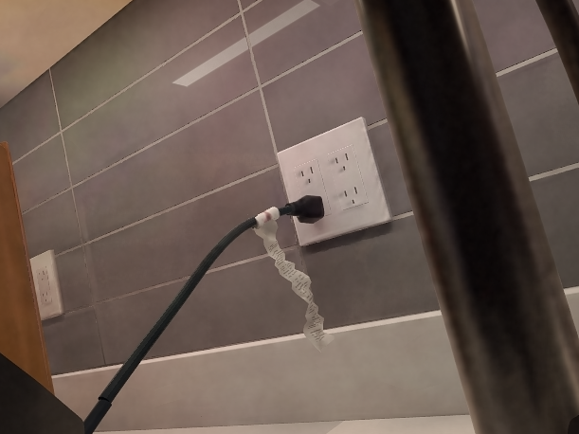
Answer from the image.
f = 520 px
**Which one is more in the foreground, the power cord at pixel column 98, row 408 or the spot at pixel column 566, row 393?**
the spot at pixel column 566, row 393

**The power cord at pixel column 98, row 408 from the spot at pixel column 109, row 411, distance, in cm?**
57.3 centimeters

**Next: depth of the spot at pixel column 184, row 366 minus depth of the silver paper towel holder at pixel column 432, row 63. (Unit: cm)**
60.9 centimeters

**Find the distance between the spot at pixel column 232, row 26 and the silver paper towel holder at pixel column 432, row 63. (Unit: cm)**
61.3 centimeters

